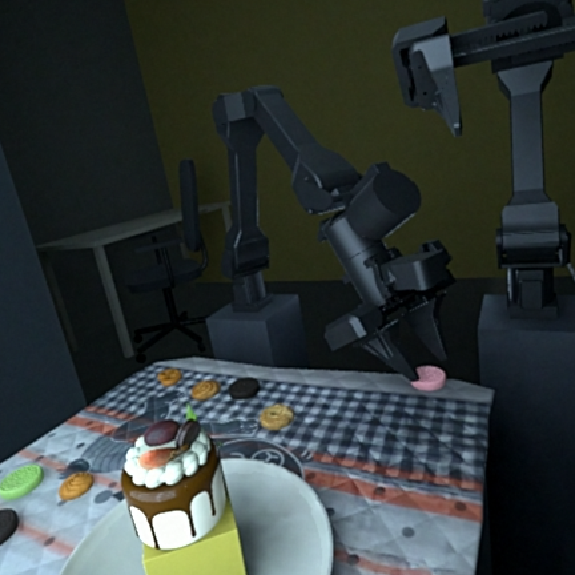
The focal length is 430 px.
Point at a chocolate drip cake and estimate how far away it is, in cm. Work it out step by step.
Pixel: (180, 465)
Opposite edges: (137, 441), (213, 527)
Apparent size = √((213 - 137)² + (527 - 441)²) = 115 px
True size ≈ 7.3 cm
Depth = focal length · true size / apparent size = 430 · 7.3 / 115 = 27.3 cm
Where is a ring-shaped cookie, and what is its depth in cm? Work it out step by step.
Pixel: (277, 415)
Opposite edges: (259, 416), (294, 416)
Apparent size = 294 - 259 = 35 px
True size ≈ 3.9 cm
Depth = focal length · true size / apparent size = 430 · 3.9 / 35 = 47.9 cm
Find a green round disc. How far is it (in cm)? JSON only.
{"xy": [7, 489], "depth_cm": 43.6}
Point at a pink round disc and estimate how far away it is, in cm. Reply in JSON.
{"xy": [429, 382], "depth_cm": 49.0}
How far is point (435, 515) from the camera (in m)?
0.332
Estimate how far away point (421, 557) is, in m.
0.301
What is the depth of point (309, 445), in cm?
43.7
